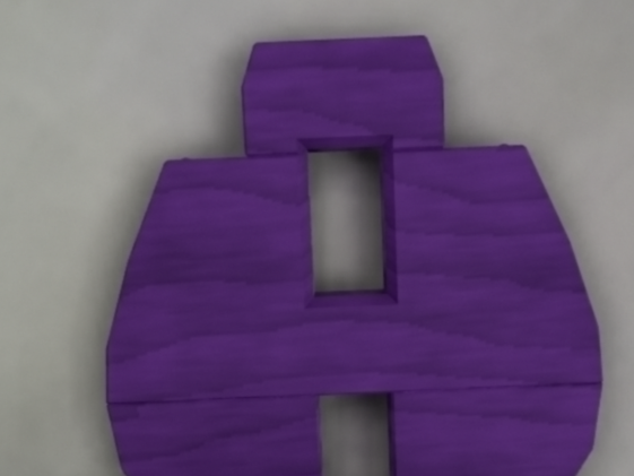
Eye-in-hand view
Query: what depth is point (201, 456) at
In centimetres, please. Round it. Answer in a sentence.
Result: The estimated depth of point (201, 456) from the camera is 8 centimeters.
Query: Is the purple plate at (248, 363) nearer than 6 centimeters to the camera or not? Yes or no?
Result: no
Query: Find the depth of point (558, 59). In centimetres, please. Round it. Answer in a sentence.
Result: Relative to the camera, point (558, 59) sits at a depth of 8 centimeters.
